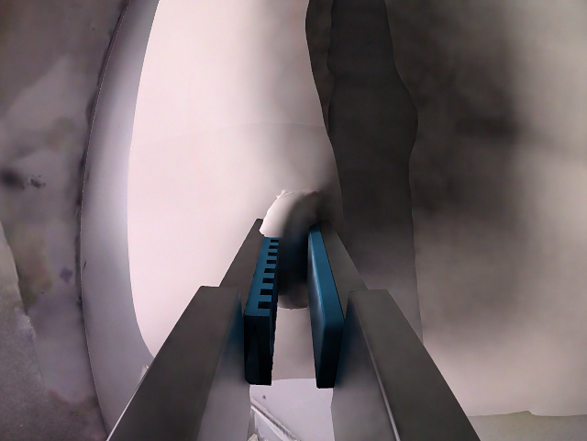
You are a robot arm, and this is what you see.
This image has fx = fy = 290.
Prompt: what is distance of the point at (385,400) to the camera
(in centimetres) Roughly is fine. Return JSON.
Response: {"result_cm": 2}

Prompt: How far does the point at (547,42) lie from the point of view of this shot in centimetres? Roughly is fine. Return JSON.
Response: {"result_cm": 16}

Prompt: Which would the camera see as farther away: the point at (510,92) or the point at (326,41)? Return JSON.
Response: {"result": "point at (326,41)"}

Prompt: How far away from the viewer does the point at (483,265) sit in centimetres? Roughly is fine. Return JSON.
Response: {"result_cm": 22}

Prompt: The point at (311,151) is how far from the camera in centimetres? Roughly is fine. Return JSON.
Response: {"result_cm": 9}

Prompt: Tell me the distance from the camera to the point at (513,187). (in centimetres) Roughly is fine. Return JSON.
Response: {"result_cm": 20}

